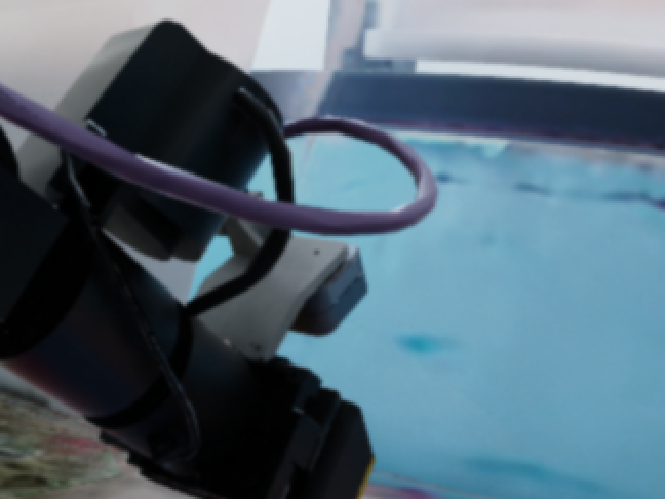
> How far away does the spot at pixel (341,122) sit from the point where this was shot?
A. 51 millimetres B. 304 millimetres C. 167 millimetres D. 92 millimetres
B.
> What is the distance between the camera and the spot at pixel (97,218)?
A. 242 millimetres B. 159 millimetres
A.
> Compare the depth of the spot at pixel (306,276) and the spot at pixel (42,317). Which is farther?
A. the spot at pixel (42,317) B. the spot at pixel (306,276)
B.
> Okay, the spot at pixel (136,446) versus the spot at pixel (341,313): which one's closer to the camera?
A. the spot at pixel (136,446) B. the spot at pixel (341,313)
A.
> How far away from the viewer does the spot at pixel (341,481) sit?
A. 172 millimetres B. 330 millimetres C. 90 millimetres D. 47 millimetres
B.
